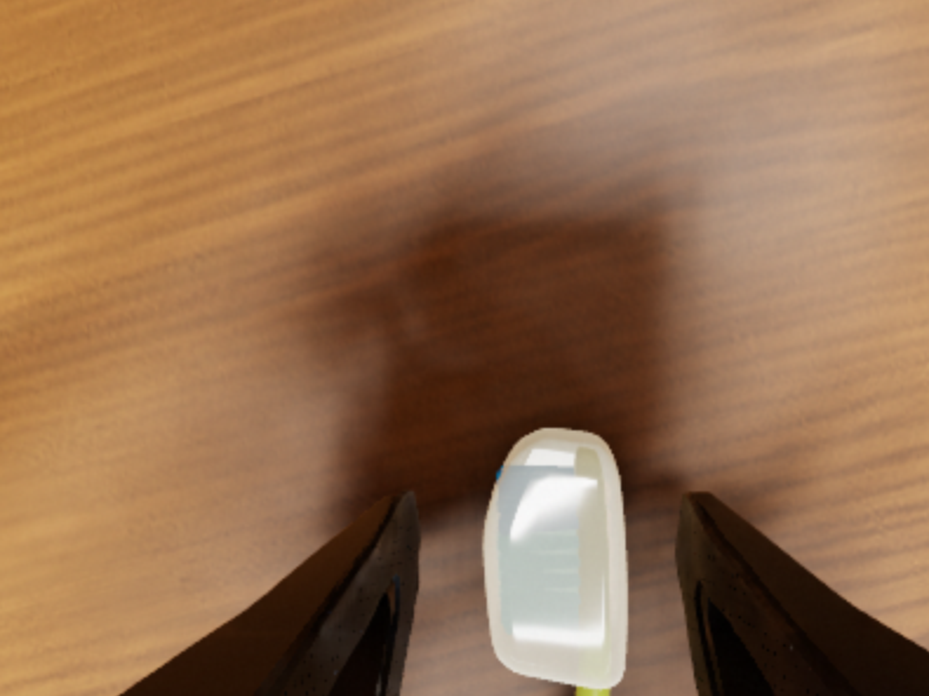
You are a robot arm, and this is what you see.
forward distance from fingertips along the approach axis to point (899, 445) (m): 0.013
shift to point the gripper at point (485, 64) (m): 0.011 to the left; 0.067 up
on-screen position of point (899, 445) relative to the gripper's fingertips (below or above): above
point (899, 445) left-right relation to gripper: right
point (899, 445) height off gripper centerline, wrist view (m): 0.007 up
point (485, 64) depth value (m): 0.097
